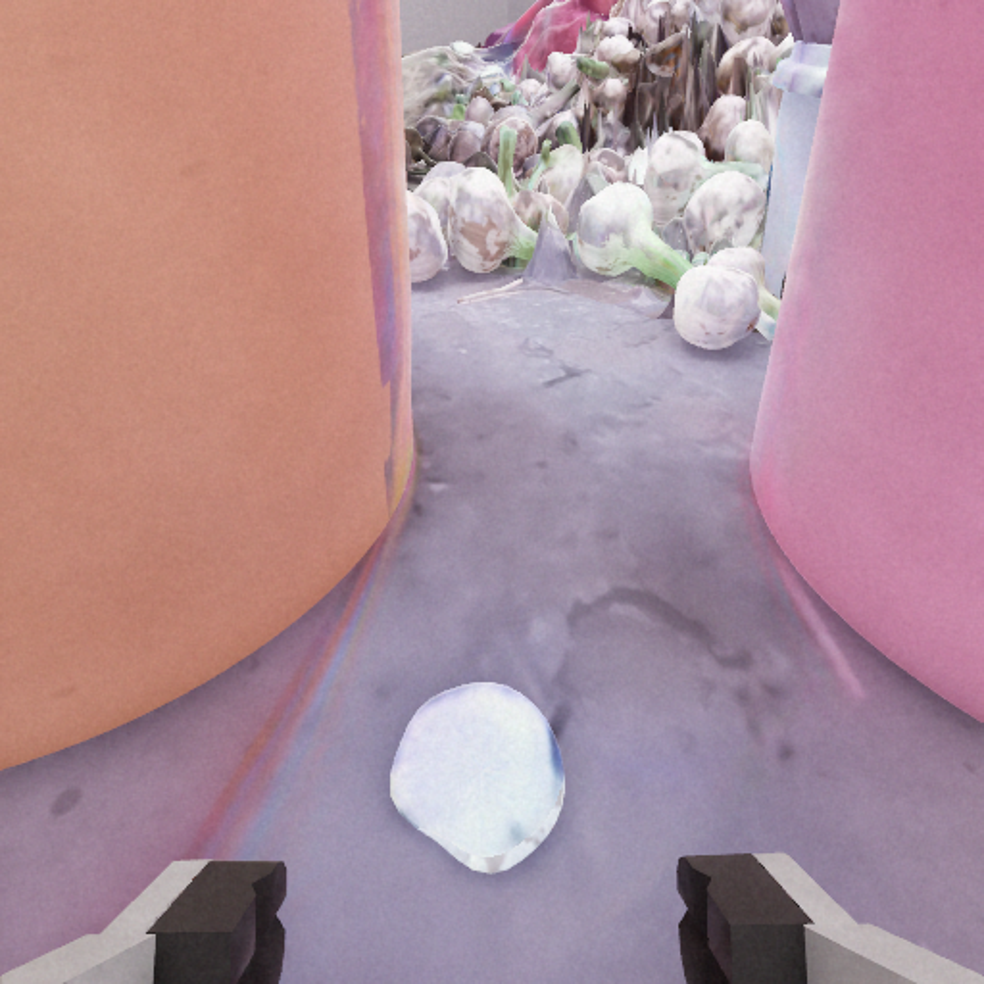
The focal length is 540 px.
**Up or down from the gripper's aim in the wrist cam: how far to the trimmed garlic bulb at (721,314)? A rough figure will do. Answer in a sentence.**
I'd say 18 cm up.

**The surface at (281,102): does the gripper go up or down in its camera picture to point straight at it? Answer in a sentence.**
I'd say up.

**How far is the surface at (848,2) from the end of the gripper fingers? A rough figure will do. Answer in a sentence.**
The surface at (848,2) is 21 cm away.

**Sideways move to line up with the trimmed garlic bulb at (721,314), please. A rough figure will do. Tell me briefly.**
13 cm right.

**Tell me whether the surface at (18,758) or the white disc at (483,790) is closer to the end effector's fingertips. Answer in a sentence.**
The white disc at (483,790) is closer.

